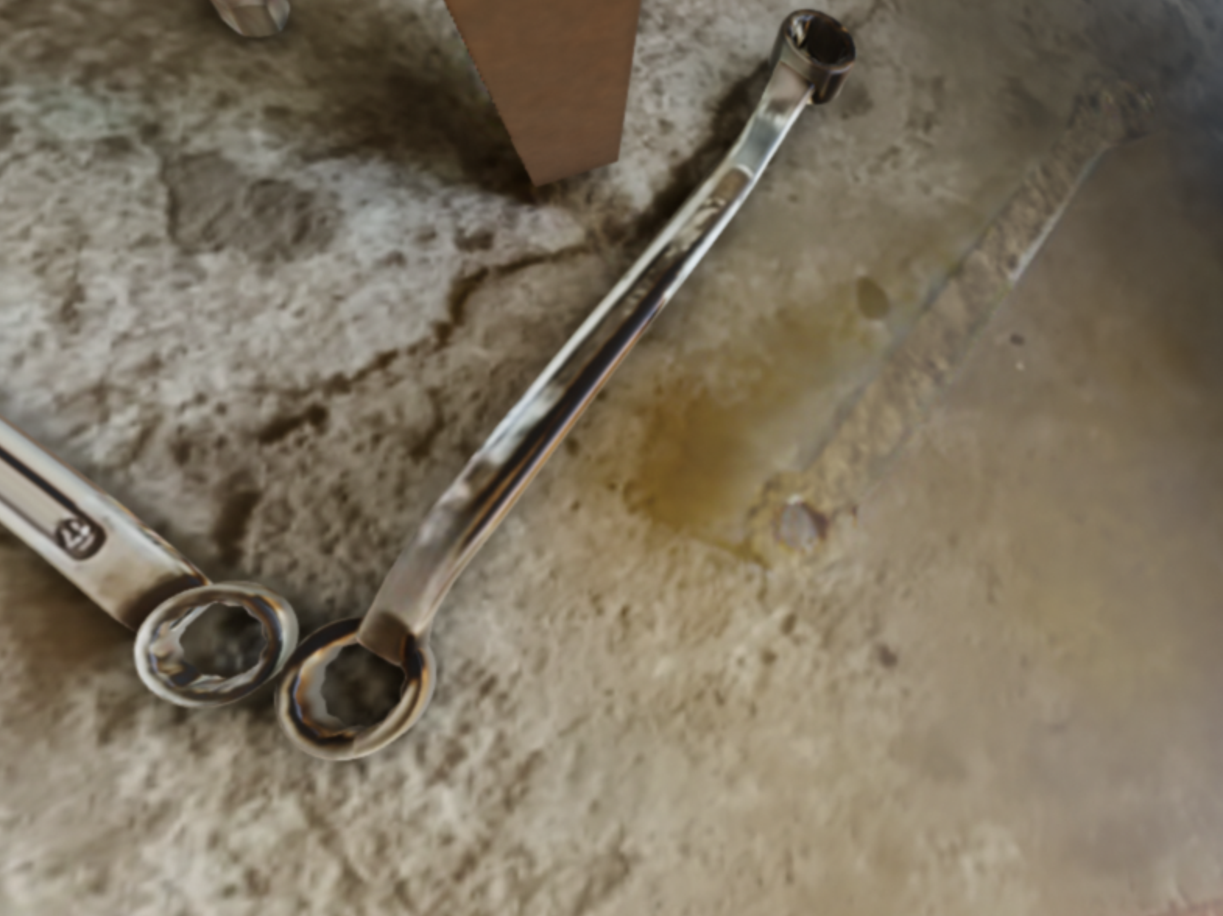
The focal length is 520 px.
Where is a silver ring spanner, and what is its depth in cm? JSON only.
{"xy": [408, 628], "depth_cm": 11.4}
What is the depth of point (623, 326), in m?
0.140
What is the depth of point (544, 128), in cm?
11.6
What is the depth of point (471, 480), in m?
0.118
